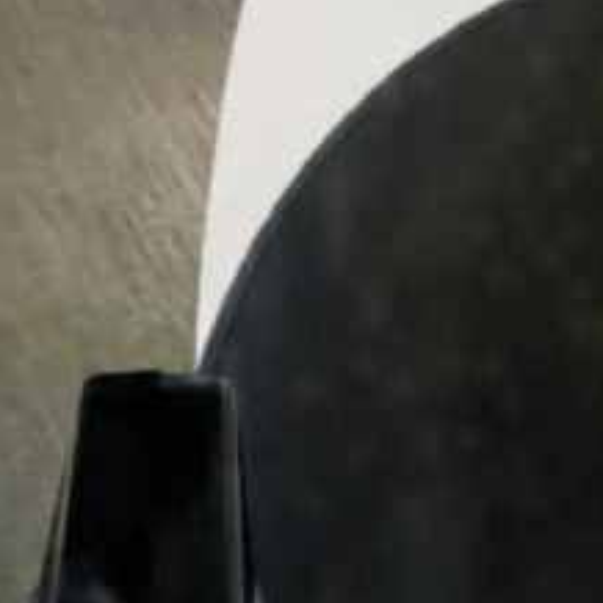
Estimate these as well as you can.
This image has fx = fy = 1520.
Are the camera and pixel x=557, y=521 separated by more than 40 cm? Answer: no
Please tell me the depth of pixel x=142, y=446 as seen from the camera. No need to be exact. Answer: Roughly 11 cm.
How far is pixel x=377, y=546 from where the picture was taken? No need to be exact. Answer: Its depth is about 19 cm.
